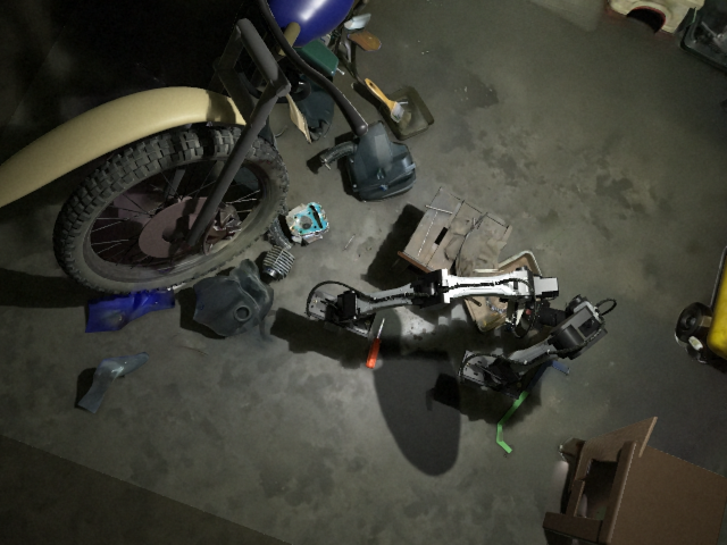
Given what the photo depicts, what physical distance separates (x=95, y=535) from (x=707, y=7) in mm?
3133

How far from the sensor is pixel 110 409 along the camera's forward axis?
221.6cm

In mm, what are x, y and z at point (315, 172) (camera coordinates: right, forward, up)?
(-175, 2507, 365)

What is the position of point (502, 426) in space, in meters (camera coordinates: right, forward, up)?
(0.488, 2.419, -0.540)

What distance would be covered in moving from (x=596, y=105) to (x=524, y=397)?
48.02 inches

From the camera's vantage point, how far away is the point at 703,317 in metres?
2.477

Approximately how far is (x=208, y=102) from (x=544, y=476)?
1677 millimetres

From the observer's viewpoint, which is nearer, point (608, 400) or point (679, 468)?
point (679, 468)

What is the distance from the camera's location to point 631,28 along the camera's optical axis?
9.440 ft

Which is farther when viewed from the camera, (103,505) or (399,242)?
(399,242)

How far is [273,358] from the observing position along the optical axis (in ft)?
7.669

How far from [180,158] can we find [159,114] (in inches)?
7.06

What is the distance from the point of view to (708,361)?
102.58 inches

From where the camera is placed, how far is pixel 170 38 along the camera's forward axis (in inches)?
99.47

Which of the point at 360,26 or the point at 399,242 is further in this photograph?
the point at 399,242

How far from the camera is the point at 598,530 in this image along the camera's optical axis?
203.1cm

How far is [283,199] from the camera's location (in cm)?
217.1
